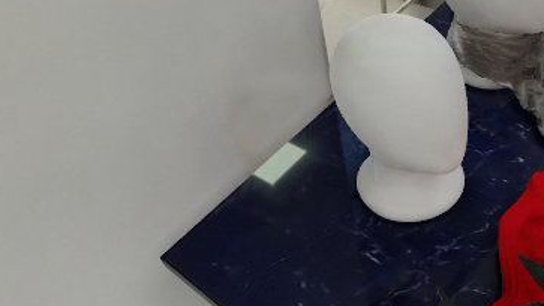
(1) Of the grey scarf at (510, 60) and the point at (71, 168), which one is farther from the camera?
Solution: The grey scarf at (510, 60).
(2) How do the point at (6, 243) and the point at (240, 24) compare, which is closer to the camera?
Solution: The point at (6, 243).
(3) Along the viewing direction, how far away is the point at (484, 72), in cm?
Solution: Around 106.0 centimeters.
